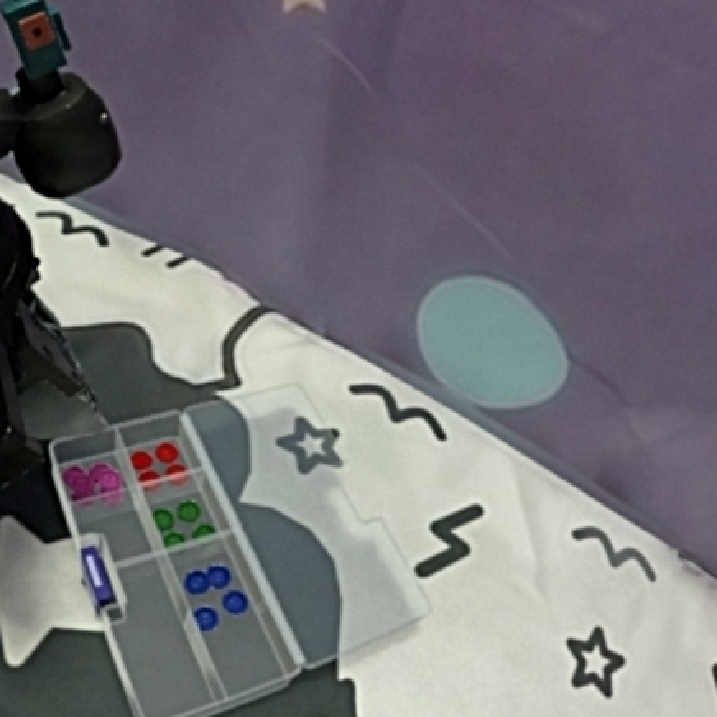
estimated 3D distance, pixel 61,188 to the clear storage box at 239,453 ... 162 mm
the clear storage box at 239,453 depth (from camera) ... 293 mm
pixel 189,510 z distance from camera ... 282 mm
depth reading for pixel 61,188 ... 160 mm
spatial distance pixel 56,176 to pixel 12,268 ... 30 mm
